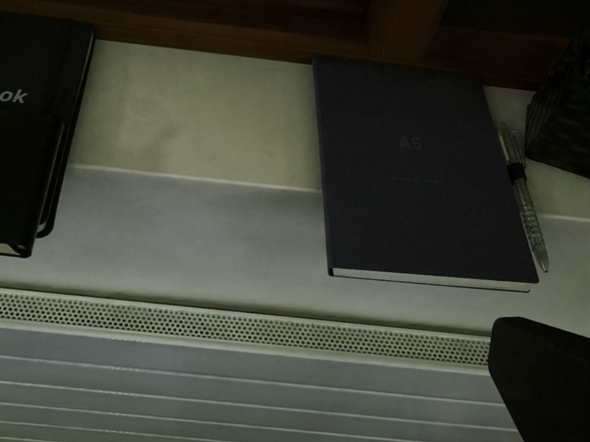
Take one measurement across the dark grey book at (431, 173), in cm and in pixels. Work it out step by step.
Real span: about 14.4 cm
Edge pixels: (321, 182), (506, 168)
Span in the image = sqrt((506 - 321)^2 + (182 - 168)^2) = 186 px
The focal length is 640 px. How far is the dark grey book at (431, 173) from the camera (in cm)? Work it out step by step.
Distance = focal length * real span / span in the image = 640 * 14.4 / 186 = 49.5 cm
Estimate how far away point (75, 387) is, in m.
0.70
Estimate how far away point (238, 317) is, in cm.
61.1
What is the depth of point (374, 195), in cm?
45.3
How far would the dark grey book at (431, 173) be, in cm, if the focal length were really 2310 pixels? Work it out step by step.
Distance = focal length * real span / span in the image = 2310 * 14.4 / 186 = 178.8 cm
